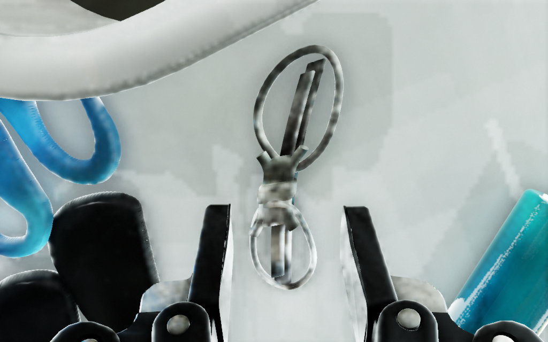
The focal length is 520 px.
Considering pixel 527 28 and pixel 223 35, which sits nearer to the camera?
pixel 223 35

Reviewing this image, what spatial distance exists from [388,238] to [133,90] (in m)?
0.098

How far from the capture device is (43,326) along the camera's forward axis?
0.179 meters

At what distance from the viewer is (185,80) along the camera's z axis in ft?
0.532

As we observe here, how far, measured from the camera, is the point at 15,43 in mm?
92

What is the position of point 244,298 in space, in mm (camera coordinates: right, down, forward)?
(-11, 46, 185)

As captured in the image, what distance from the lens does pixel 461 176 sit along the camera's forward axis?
17.0cm

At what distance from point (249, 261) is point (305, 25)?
0.081 metres

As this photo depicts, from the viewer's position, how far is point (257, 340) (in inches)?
7.46

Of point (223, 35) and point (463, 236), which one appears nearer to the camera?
point (223, 35)

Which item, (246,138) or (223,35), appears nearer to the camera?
(223,35)

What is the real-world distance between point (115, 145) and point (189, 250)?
4.5cm

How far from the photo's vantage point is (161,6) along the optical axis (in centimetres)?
9.0

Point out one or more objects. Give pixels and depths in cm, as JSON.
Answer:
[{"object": "blue scissors", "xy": [65, 169], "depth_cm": 16.2}]

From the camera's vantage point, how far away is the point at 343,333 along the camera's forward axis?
0.617 feet

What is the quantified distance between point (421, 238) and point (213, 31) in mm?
116

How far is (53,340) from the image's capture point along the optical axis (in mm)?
105

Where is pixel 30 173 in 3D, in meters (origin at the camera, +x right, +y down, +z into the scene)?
(-0.078, 0.001, 0.165)
